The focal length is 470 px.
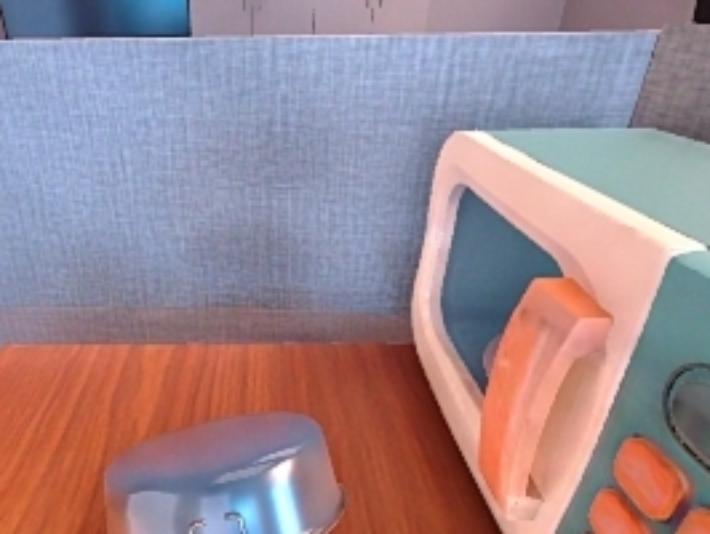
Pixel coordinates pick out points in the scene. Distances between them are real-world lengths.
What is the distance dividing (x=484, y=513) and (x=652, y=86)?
0.24 metres

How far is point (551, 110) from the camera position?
33.1cm

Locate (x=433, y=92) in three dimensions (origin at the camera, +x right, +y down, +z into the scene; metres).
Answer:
(0.045, -0.117, 0.324)

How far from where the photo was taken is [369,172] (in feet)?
1.15

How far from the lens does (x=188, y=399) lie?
273mm

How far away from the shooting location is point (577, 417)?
18.6 centimetres

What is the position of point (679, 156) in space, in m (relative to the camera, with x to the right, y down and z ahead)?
(0.128, -0.048, 0.232)

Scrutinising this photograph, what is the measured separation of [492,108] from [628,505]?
0.24 meters

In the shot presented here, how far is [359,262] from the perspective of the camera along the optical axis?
15.21 inches

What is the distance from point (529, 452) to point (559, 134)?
6.09 inches

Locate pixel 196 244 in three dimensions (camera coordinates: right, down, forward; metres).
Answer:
(-0.141, -0.020, 0.381)

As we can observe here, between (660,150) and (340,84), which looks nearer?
(660,150)

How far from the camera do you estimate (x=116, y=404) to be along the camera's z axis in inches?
10.24

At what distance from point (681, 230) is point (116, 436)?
25.9cm

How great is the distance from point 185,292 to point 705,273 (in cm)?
35.9

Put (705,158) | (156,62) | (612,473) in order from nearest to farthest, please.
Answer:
(612,473) → (705,158) → (156,62)

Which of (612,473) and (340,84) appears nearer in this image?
(612,473)

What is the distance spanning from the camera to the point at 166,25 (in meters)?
1.44

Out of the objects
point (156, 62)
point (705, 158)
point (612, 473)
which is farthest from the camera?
point (156, 62)

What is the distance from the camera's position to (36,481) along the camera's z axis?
0.21m

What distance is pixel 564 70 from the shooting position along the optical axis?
1.047 feet

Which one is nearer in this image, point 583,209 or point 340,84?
point 583,209

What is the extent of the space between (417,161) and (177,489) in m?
0.27
